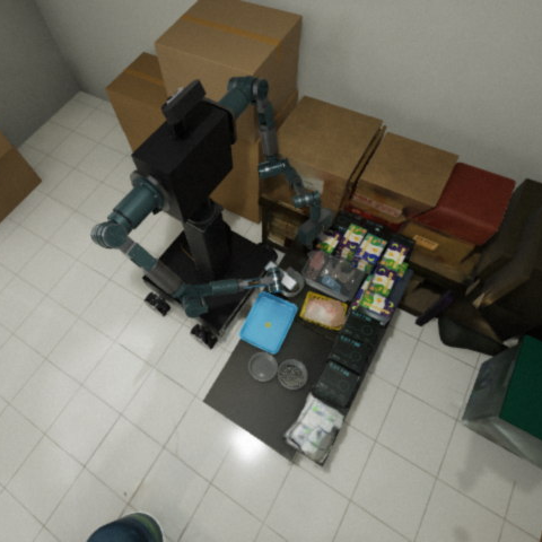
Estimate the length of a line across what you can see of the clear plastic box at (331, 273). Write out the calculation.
Real size ≈ 17.0 cm
Endpoints: (323, 292), (339, 259)
Size in the image = √((339 - 323)² + (292 - 259)²) = 37 px
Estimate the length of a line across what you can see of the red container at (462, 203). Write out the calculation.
Real size ≈ 30.5 cm
Endpoints: (451, 234), (477, 167)
Size in the image = √((477 - 451)² + (234 - 167)²) = 72 px
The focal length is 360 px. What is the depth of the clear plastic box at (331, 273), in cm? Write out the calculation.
Distance = focal length · real size / size in the image = 360 · 17.0 / 37 = 165.4 cm
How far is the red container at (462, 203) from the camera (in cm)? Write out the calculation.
Distance = focal length · real size / size in the image = 360 · 30.5 / 72 = 152.5 cm
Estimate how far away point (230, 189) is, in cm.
232.4
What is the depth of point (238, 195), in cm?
233.6
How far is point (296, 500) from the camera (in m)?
1.77
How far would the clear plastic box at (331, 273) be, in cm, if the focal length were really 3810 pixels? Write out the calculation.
Distance = focal length · real size / size in the image = 3810 · 17.0 / 37 = 1750.5 cm
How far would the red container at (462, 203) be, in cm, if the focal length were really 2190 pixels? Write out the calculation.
Distance = focal length · real size / size in the image = 2190 · 30.5 / 72 = 927.7 cm
